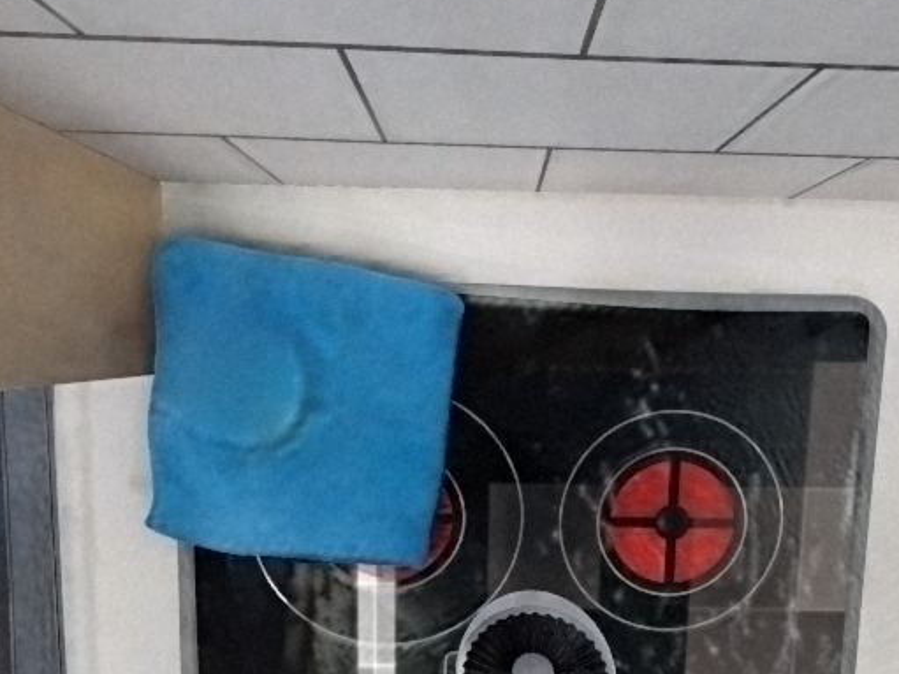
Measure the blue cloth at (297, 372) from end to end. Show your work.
Real size: about 11.2 cm
Opposite edges: (276, 557), (311, 258)
Apparent size = sqrt((311 - 276)^2 + (557 - 258)^2) = 301 px
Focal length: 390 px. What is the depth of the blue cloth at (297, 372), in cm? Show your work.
Distance from the camera = focal length * real size / apparent size = 390 * 11.2 / 301 = 14.5 cm
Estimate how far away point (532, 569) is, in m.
0.16
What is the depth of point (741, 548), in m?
0.16
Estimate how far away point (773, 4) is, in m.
0.07
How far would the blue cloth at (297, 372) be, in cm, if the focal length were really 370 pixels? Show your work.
Distance from the camera = focal length * real size / apparent size = 370 * 11.2 / 301 = 13.8 cm
